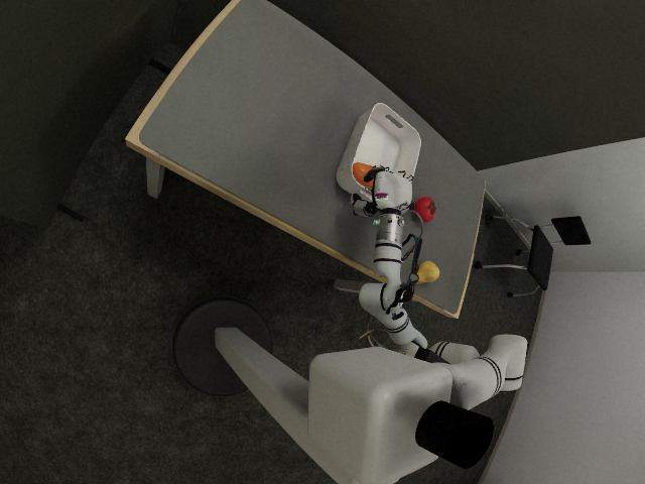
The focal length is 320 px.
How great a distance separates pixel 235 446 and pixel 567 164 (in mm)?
2765

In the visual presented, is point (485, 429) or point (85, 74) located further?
point (85, 74)

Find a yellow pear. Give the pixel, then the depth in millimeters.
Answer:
(424, 271), 978 millimeters

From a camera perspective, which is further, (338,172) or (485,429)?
(338,172)

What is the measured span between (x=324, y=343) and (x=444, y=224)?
98.8 centimetres

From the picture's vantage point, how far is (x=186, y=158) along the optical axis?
67.8cm

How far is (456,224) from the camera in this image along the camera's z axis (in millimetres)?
1143

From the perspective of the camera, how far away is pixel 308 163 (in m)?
0.838

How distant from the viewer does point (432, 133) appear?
1105 millimetres

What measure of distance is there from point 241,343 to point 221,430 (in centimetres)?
77.4

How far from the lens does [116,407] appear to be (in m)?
1.160

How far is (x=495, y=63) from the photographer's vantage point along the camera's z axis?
888 mm

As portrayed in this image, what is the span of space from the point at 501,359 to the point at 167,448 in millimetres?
1571

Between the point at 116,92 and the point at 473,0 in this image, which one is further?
the point at 116,92

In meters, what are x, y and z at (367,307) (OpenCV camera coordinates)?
(0.093, 0.135, 0.656)

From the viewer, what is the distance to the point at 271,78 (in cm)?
79.0

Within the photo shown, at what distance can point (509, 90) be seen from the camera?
965 millimetres

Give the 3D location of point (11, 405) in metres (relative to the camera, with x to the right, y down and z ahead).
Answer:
(-1.473, 0.776, 0.868)
